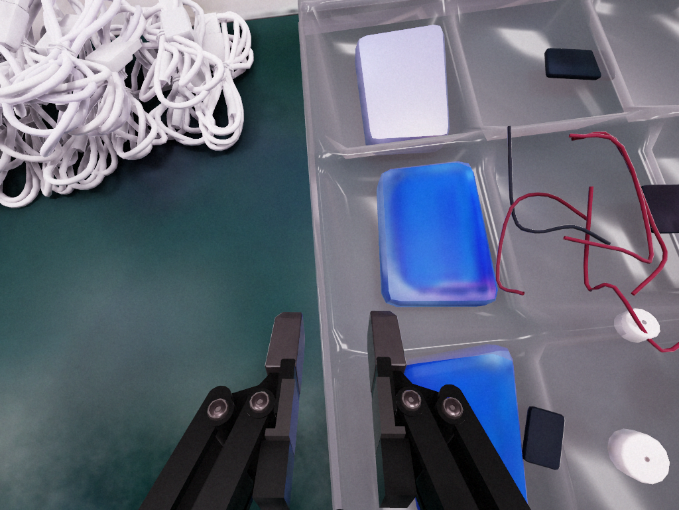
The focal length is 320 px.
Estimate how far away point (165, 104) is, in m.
0.171
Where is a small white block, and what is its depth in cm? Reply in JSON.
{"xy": [412, 103], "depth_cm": 17.4}
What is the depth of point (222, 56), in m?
0.199
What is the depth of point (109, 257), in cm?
18.3
